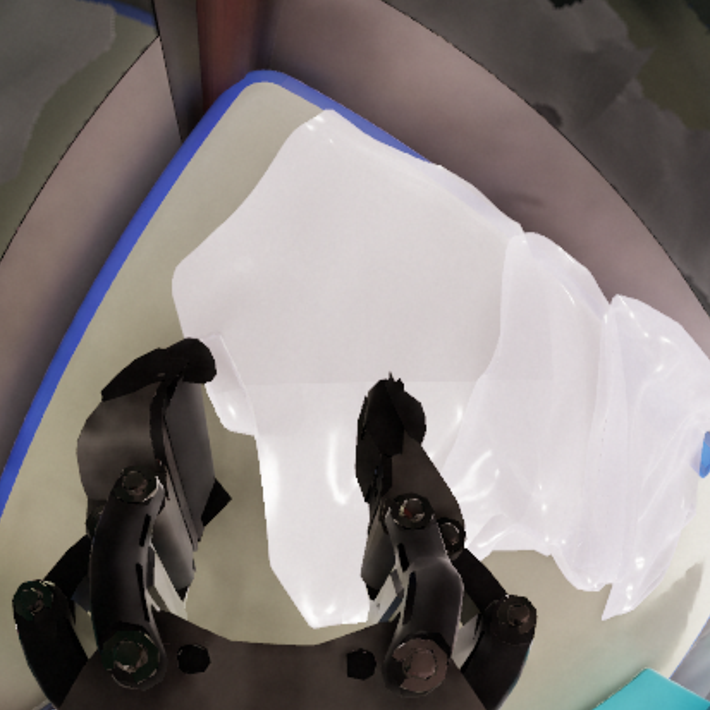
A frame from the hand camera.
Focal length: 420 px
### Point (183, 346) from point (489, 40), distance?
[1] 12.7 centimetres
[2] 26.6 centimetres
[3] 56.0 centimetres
[1]

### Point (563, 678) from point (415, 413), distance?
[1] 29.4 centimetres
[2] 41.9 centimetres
[1]

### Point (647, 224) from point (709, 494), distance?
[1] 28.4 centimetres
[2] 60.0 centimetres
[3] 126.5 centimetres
[1]

